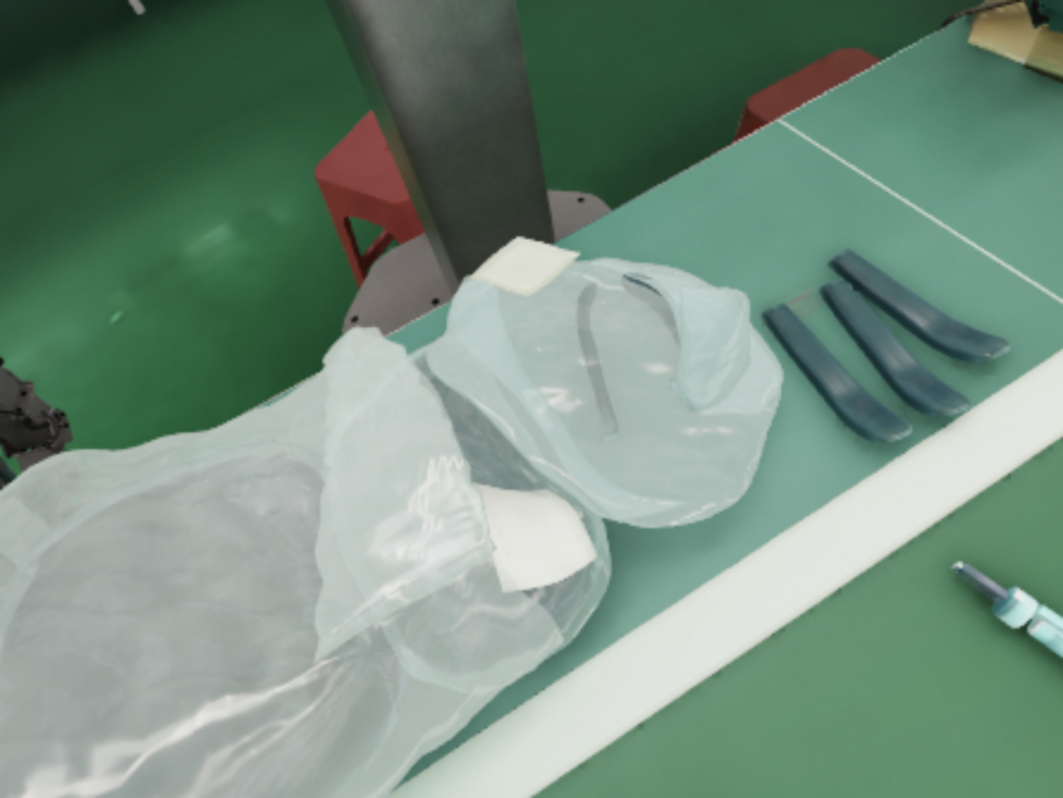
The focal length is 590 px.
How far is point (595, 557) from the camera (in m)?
0.310
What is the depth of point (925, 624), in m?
0.332
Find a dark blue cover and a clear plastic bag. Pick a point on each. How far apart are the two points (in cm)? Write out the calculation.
Dark blue cover: at (916, 321), depth ≈ 41.2 cm
Clear plastic bag: at (591, 359), depth ≈ 41.2 cm
Difference in the image plane ≈ 23.1 cm
Depth difference = 41.2 - 41.2 = 0.0 cm
Distance = √(difference in the image plane² + depth difference²) = √(23.1² + 0.0²) = 23.1 cm
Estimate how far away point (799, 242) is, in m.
0.479
